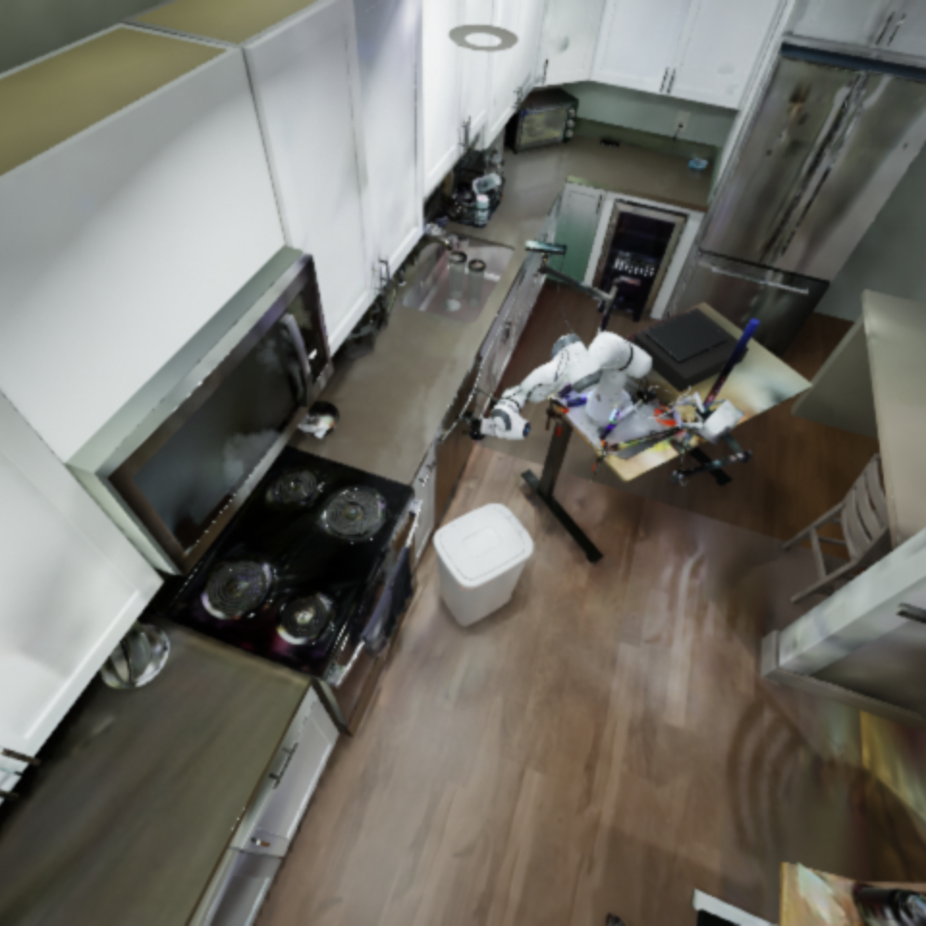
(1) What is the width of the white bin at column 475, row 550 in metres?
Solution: 0.39 m
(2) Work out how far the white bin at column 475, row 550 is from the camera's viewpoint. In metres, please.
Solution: 2.40 m
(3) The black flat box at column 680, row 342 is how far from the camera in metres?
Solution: 2.75 m
